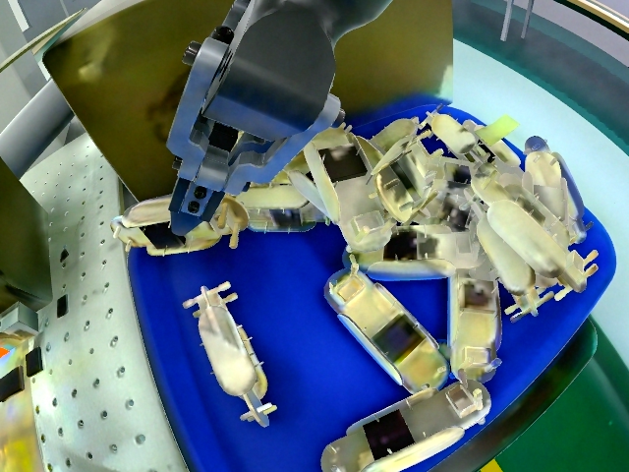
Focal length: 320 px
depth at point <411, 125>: 9.7 inches
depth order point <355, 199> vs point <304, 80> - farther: point <355, 199>
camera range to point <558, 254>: 5.0 inches
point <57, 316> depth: 7.8 inches
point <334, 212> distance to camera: 6.6 inches
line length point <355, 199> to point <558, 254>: 4.6 inches
